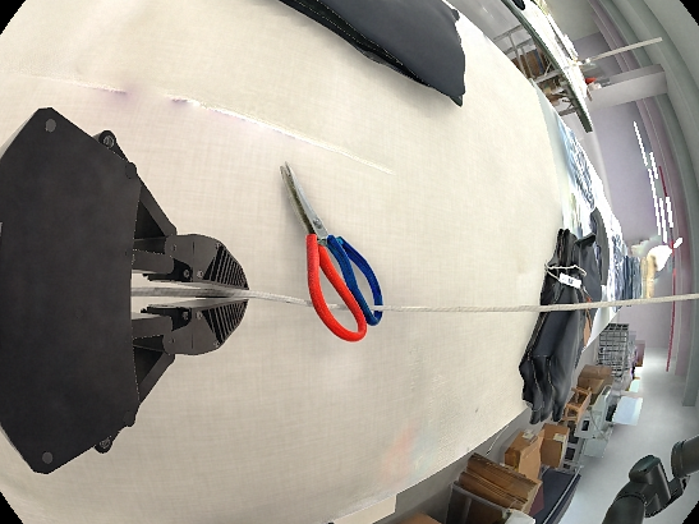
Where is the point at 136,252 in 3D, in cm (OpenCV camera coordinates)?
(-7.3, -0.3, 8.1)

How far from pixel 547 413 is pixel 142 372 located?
3.172 feet

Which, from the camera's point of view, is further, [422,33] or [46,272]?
[422,33]

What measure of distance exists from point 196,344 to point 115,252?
69mm

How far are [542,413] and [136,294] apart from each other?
962mm

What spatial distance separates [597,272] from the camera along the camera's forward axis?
75.7 centimetres

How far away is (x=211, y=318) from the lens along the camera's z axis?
0.428 ft

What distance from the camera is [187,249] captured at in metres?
0.112

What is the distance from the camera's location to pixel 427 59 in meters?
0.381

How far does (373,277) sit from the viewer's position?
0.330m

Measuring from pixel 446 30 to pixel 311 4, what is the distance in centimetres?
31.6

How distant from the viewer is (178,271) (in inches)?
4.54

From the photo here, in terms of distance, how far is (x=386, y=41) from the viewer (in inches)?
12.98

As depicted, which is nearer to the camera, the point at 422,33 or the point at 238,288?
the point at 238,288

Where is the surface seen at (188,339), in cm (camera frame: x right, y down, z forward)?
(-7.0, 3.4, 11.0)

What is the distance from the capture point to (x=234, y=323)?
156 millimetres

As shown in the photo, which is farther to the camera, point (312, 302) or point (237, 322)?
point (312, 302)

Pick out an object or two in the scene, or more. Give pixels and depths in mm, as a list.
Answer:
- folded black garment [570, 338]: 587 mm
- cord [630, 302]: 199 mm
